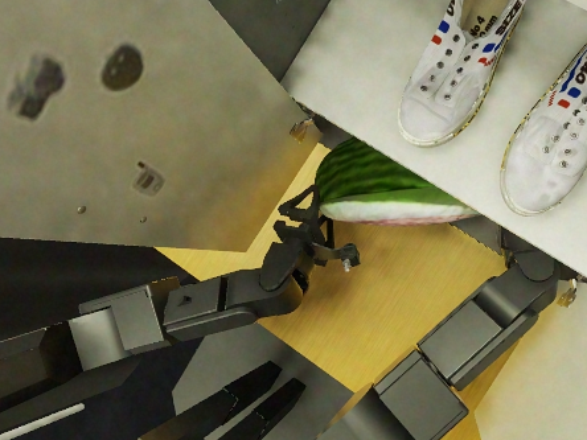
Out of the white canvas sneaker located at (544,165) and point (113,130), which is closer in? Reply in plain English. The white canvas sneaker located at (544,165) and point (113,130) differ in depth, and the closer of them is point (113,130).
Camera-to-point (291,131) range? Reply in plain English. Point (291,131) is at a depth of 74.8 centimetres.
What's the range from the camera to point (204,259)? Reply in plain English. Measured from the camera, point (204,259) is 107.3 centimetres away.
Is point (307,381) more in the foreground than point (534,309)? nope
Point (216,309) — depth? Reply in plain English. In camera coordinates, point (216,309) has a depth of 72.2 centimetres.
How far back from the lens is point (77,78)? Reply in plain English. Point (77,78) is at a depth of 38.2 centimetres.
